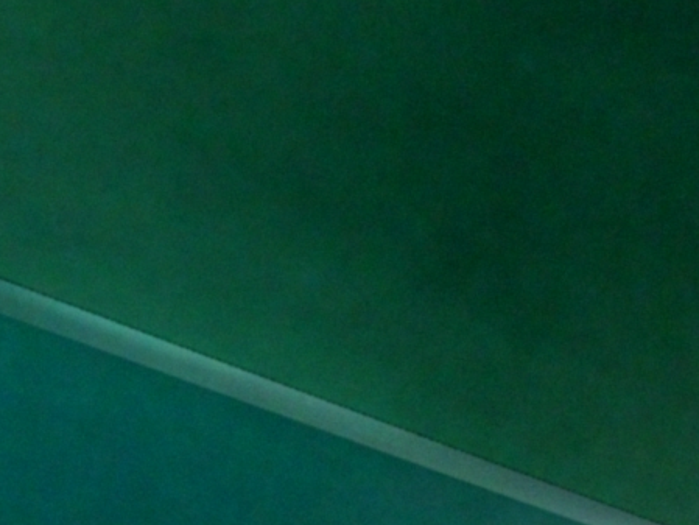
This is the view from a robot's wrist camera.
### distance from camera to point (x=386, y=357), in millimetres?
192 millimetres.

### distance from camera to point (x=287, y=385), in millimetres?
192 millimetres.

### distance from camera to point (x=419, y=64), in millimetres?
160 millimetres.

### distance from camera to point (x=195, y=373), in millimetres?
186 millimetres.

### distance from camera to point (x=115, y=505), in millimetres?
201 millimetres.

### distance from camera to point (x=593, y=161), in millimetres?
175 millimetres.

